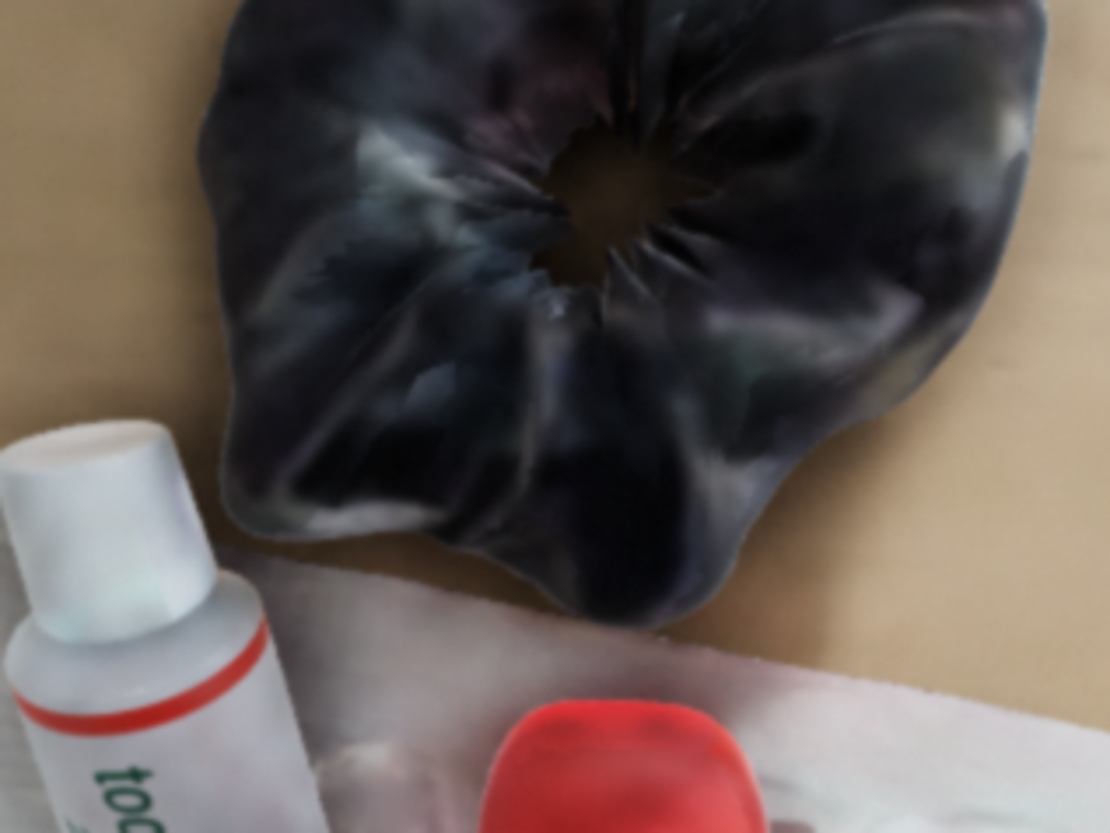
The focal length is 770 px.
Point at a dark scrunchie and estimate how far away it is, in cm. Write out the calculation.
Pixel: (600, 432)
Edges: (217, 77), (994, 279)
Size in the image = sqrt((994 - 217)**2 + (279 - 77)**2) = 803 px
Physical size ~ 8.3 cm
Depth = focal length * physical size / size in the image = 770 * 8.3 / 803 = 8.0 cm
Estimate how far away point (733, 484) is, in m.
0.09
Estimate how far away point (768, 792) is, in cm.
10.6
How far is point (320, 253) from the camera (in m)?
0.08
